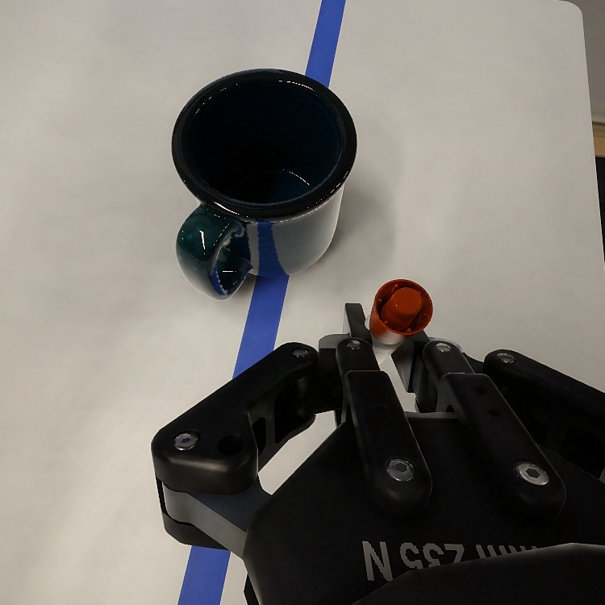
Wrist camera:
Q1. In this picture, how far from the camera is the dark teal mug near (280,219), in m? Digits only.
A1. 0.198

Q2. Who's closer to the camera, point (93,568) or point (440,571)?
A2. point (440,571)

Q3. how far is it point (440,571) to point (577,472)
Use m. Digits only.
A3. 0.060

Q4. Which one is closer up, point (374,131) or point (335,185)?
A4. point (335,185)

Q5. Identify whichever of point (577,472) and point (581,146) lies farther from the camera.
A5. point (581,146)

